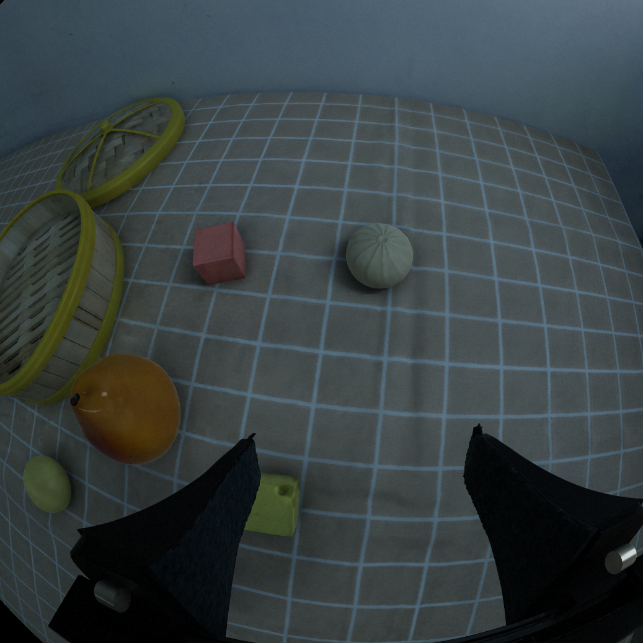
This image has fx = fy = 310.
Depth-wise, which is further back, the pink cube seen at (x=211, y=242) or the steamer lid seen at (x=108, y=168)? the steamer lid
what is distance between the steamer basket seen at (x=81, y=260) and the pink cube seen at (x=211, y=242)
Report lengths in millimeters. about 115 mm
How far back from the lens is the white bun seen at (x=368, y=257) in millimeters? about 215 mm
